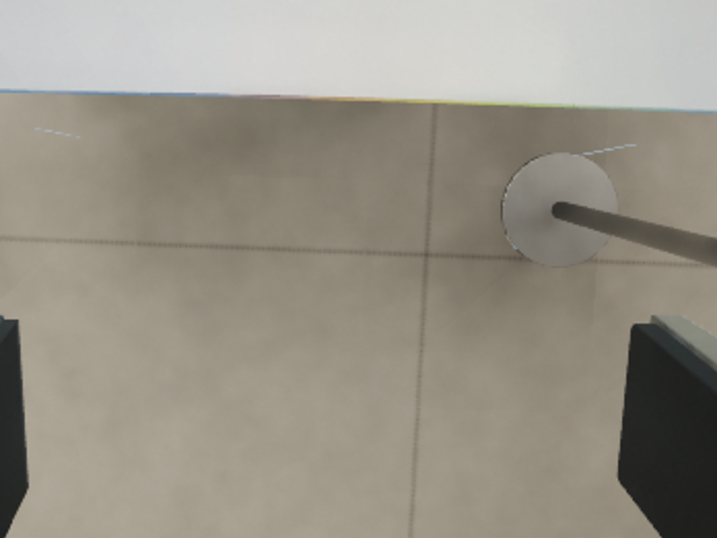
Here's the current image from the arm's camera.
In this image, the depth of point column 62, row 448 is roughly 1.25 m.
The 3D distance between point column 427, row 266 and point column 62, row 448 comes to 0.52 m.
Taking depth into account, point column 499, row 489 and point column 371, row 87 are 0.91 m apart.
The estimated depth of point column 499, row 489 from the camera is 1.30 m.
